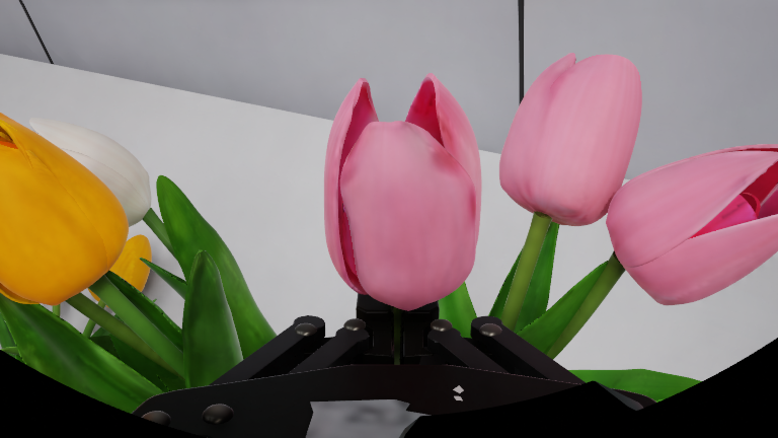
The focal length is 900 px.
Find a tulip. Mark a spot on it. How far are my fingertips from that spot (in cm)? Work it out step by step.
Where the fingertips would meet: at (397, 303), depth ~ 21.5 cm
Tulip: at (405, 231), depth ~ 15.8 cm
Forward = object depth - fingertip depth = 15.8 - 21.5 = -5.7 cm
Right of the fingertips ~ 0.1 cm
Down from the fingertips ~ -1.8 cm
Distance = sqrt(forward**2 + right**2 + down**2) = sqrt((-5.7)**2 + 0.1**2 + (-1.8)**2) = 6.0 cm
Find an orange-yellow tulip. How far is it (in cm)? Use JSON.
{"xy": [51, 193], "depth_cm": 20.2}
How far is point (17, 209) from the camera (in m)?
0.198
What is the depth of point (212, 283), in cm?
21.3
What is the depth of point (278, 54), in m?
0.657
